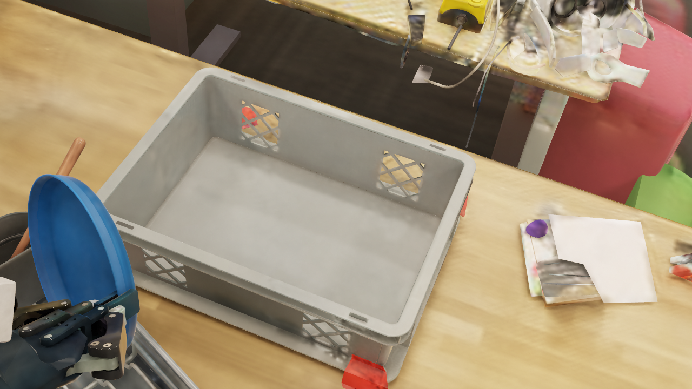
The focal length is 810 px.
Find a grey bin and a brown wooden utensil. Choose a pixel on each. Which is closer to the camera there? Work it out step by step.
Grey bin: at (355, 270), depth ≈ 105.4 cm
Brown wooden utensil: at (74, 147), depth ≈ 86.1 cm
Depths: 86.1 < 105.4
Answer: brown wooden utensil
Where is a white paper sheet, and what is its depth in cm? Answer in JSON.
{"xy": [605, 258], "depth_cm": 108.3}
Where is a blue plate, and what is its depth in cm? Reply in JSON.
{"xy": [68, 220], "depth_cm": 77.1}
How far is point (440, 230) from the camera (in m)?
0.958
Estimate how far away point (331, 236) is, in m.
1.087
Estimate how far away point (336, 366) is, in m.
0.950
